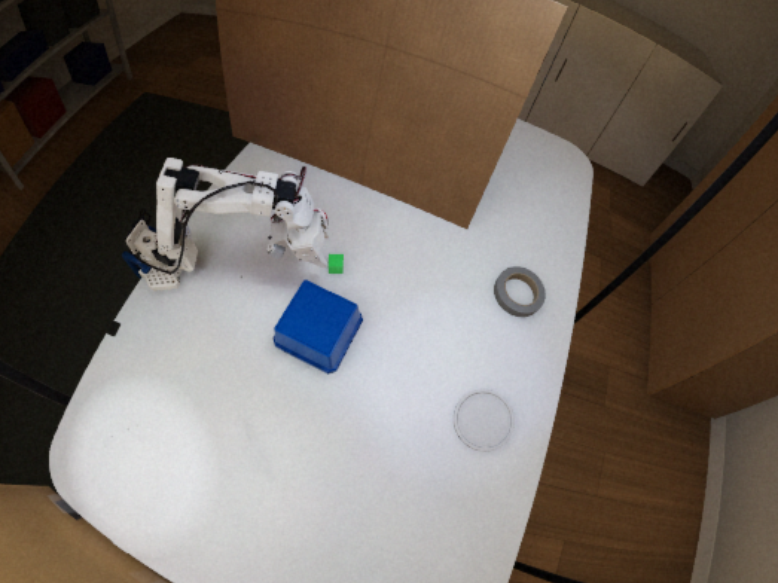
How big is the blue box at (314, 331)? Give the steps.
Physical size ~ 11.5 cm
Edges: (300, 360), (334, 293)
Size in pixels = sqrt((334 - 300)**2 + (360 - 293)**2) = 75 px
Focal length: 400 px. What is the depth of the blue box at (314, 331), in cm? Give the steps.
Depth = focal length * physical size / size in pixels = 400 * 11.5 / 75 = 61.3 cm
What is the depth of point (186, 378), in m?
0.53
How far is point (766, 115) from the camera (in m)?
1.12
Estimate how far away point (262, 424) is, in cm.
53.3
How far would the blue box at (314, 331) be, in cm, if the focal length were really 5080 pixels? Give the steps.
Depth = focal length * physical size / size in pixels = 5080 * 11.5 / 75 = 778.9 cm
